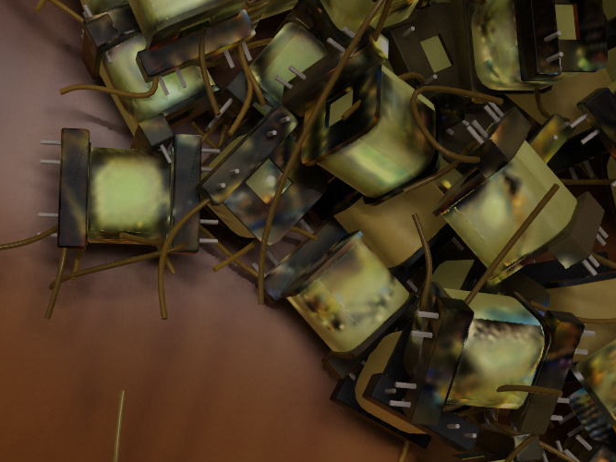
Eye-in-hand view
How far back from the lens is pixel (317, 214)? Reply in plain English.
15.0 cm, roughly.

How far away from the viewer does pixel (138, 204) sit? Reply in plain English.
Somewhere near 13.3 cm.

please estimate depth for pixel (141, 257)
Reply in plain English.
It's about 13.2 cm away.

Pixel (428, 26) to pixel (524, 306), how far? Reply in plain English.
I get 4.5 cm.

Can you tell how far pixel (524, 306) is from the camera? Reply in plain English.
Depth: 13.3 cm.

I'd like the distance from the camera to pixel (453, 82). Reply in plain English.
It's 14.7 cm away.

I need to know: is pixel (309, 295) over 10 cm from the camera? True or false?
True.

